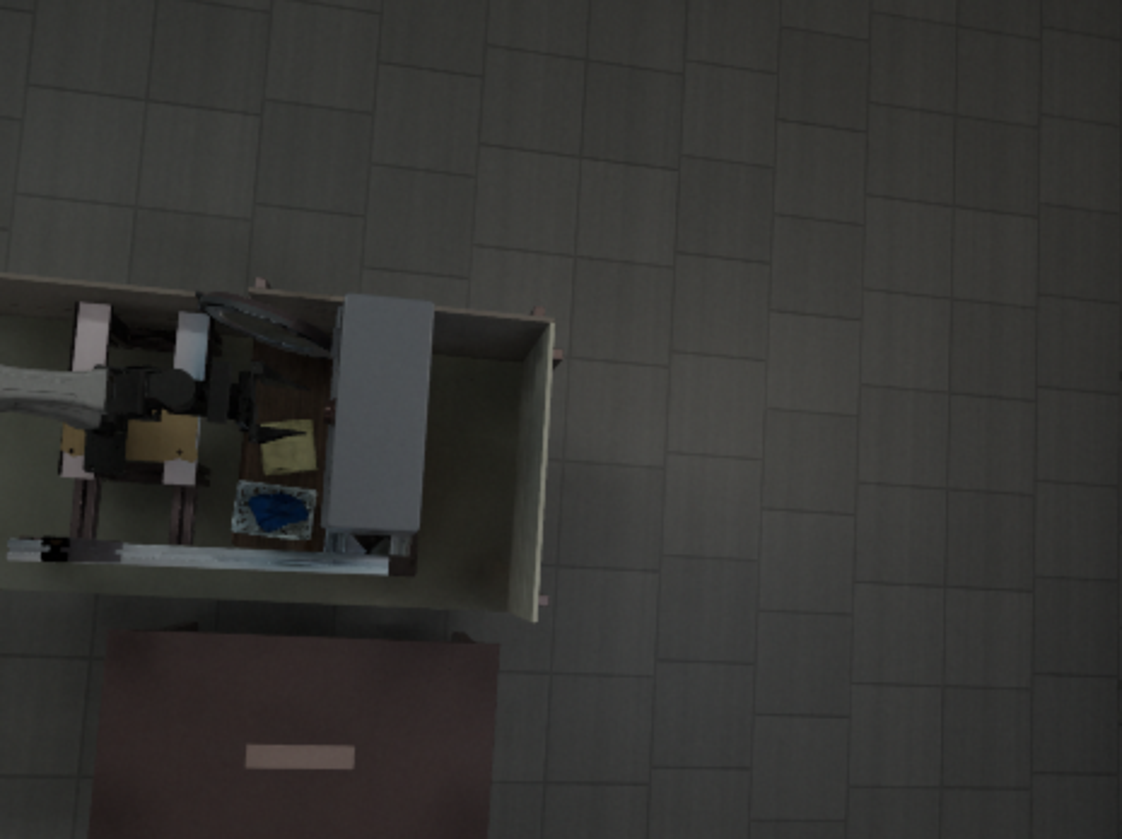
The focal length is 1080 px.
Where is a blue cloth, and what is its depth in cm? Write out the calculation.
Position in the image: (283, 505)
Endpoints: (255, 517), (301, 500)
Size in the image = √((301 - 255)² + (517 - 500)²) = 49 px
Physical size ≈ 9.0 cm
Distance = focal length · physical size / size in the image = 1080 · 9.0 / 49 = 198.4 cm
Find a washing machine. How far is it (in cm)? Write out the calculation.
Position in the image: (392, 461)
Endpoints: (369, 534), (387, 296)
Size in the image = √((387 - 369)² + (534 - 296)²) = 239 px
Physical size ≈ 38.3 cm
Distance = focal length · physical size / size in the image = 1080 · 38.3 / 239 = 173.1 cm
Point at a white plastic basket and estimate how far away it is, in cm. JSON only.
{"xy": [307, 495], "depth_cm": 211.6}
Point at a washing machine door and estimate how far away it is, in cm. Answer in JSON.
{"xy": [254, 314], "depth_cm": 183.5}
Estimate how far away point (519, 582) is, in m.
2.159
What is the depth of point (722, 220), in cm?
331.8
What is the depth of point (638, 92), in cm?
329.8
